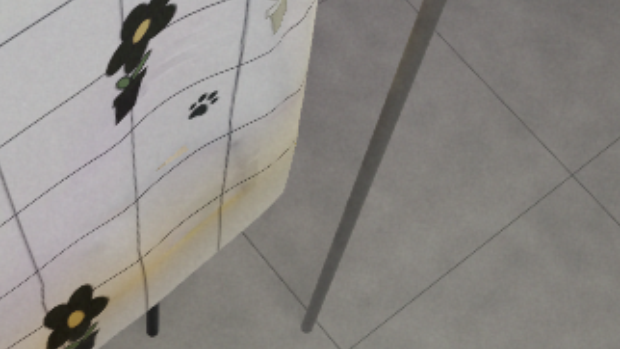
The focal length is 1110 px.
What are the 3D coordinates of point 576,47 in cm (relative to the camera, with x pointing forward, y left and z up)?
(232.0, -56.0, 26.7)

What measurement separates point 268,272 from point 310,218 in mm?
136

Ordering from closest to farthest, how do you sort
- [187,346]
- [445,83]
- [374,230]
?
[187,346], [374,230], [445,83]

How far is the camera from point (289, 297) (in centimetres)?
199.7

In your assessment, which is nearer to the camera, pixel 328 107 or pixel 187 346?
pixel 187 346

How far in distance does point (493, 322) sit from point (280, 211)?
17.53 inches

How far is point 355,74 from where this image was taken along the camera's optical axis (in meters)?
2.222

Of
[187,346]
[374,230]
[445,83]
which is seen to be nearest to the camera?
[187,346]

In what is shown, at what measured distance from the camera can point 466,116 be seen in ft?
7.257

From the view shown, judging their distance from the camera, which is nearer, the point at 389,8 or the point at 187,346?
the point at 187,346

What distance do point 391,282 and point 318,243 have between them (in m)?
0.153

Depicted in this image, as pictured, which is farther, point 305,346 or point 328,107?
point 328,107

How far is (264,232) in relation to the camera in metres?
2.047

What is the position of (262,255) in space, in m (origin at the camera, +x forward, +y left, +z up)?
(2.026, 0.086, -0.148)

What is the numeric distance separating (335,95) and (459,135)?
0.843 ft

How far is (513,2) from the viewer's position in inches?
92.51

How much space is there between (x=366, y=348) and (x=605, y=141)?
2.202 ft

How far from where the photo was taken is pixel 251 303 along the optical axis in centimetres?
198.3

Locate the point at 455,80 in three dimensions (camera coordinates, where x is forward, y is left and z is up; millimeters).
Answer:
(2246, -295, 191)

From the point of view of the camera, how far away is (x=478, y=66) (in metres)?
2.268

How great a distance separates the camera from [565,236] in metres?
2.122

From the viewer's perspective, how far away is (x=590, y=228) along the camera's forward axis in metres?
2.136

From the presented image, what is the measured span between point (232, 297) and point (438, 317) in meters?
0.377
